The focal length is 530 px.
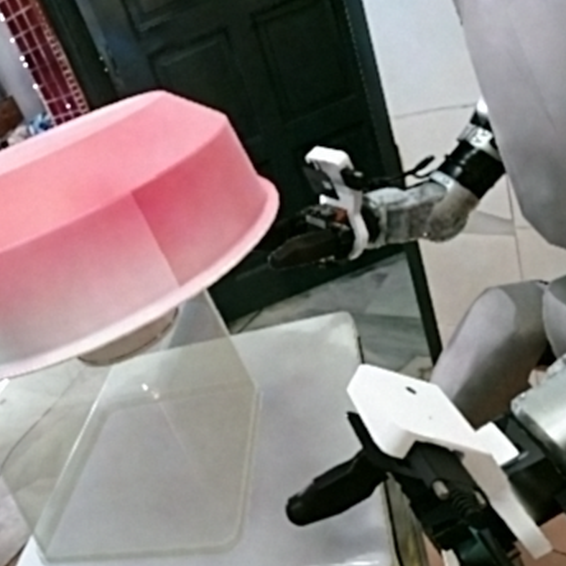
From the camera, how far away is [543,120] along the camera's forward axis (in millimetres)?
418

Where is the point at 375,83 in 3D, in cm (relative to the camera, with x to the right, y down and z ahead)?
(16.5, -39.2, 105.4)

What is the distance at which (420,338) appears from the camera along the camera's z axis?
1.70m

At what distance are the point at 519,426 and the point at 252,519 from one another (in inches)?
8.16

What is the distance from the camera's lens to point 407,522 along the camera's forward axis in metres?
0.50

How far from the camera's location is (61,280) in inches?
9.64

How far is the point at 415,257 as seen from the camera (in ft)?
4.12

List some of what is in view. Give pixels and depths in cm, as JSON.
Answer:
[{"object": "clear tub", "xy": [173, 466], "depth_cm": 35.2}, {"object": "pink basin", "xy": [38, 245], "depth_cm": 23.8}]

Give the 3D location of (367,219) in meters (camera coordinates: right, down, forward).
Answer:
(0.081, -0.071, 0.583)

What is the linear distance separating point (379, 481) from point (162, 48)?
1.51m

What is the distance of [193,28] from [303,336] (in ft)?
4.25

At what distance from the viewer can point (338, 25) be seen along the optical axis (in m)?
1.67

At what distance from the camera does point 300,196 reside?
73.74 inches

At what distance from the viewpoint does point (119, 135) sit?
10.68 inches
